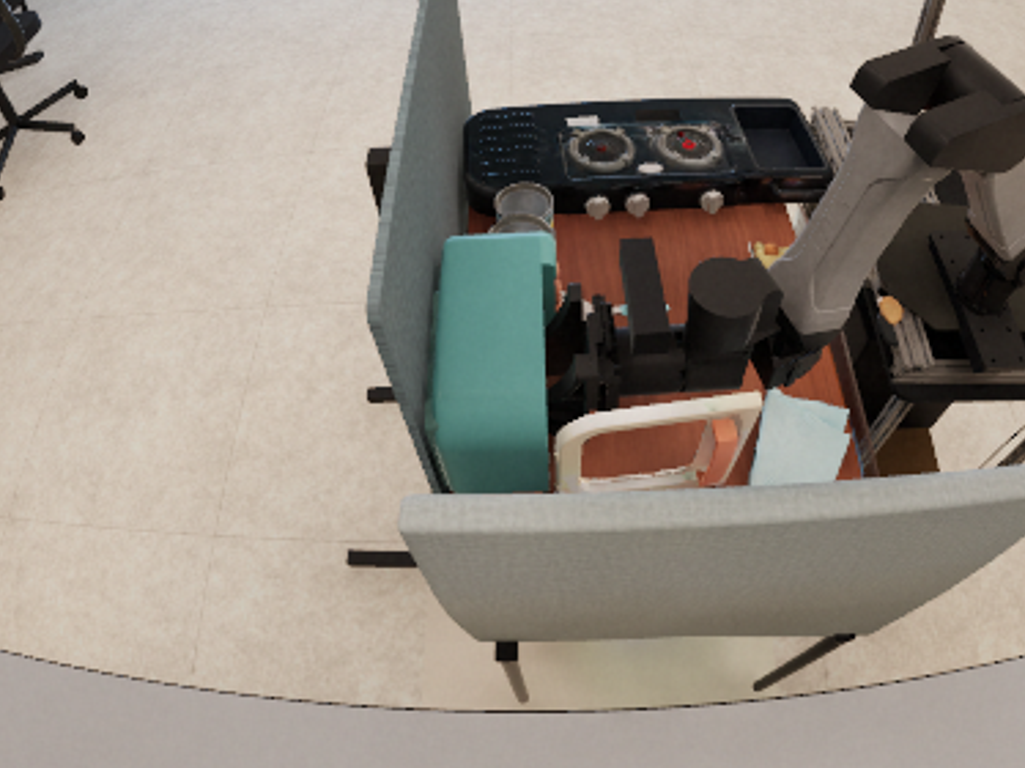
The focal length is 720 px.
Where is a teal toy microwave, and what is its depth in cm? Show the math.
Location: (483, 319)
Edges: (430, 357), (545, 364)
Span in the image = sqrt((545 - 430)**2 + (364 - 357)**2) = 115 px
Actual span ~ 9.0 cm
Distance from the camera = focal length * actual span / span in the image = 720 * 9.0 / 115 = 56.3 cm
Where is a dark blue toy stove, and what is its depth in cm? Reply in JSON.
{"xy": [694, 157], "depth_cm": 83.2}
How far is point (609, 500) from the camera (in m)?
0.443
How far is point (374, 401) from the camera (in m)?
1.530
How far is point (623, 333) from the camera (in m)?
0.564
